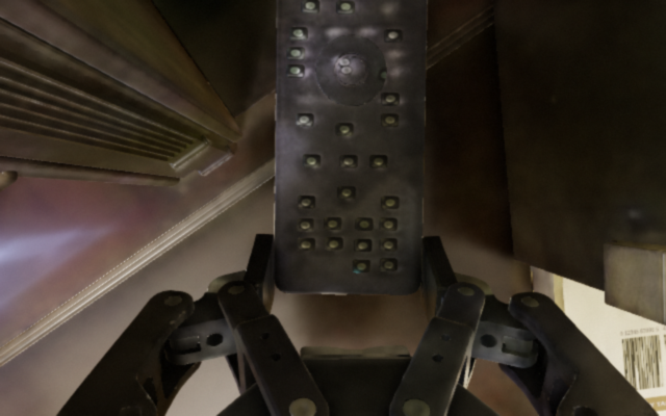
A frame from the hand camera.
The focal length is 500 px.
- Is the camera more than 9.4cm away from the remote control at (350, 122)? (yes/no)
= Yes.
- Estimate the depth separation of point (97, 267) relative to point (534, 161). Use centimeters. Digits only.
= 3.7
- Check if point (11, 24) is closer to camera than point (0, 382). (yes/no)
= Yes.
- dist point (0, 382) to the remote control at (350, 122)? Use centimeters. Digits only.
= 22.3
